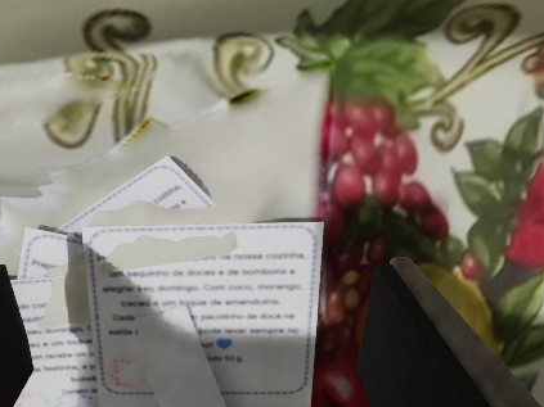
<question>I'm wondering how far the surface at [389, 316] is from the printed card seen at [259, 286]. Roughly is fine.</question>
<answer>4 cm</answer>
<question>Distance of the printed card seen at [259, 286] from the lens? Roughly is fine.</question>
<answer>10 cm</answer>
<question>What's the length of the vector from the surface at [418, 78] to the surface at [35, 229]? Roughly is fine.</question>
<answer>11 cm</answer>
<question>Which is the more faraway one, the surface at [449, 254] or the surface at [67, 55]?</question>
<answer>the surface at [449, 254]</answer>
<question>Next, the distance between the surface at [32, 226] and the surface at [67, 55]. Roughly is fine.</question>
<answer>5 cm</answer>
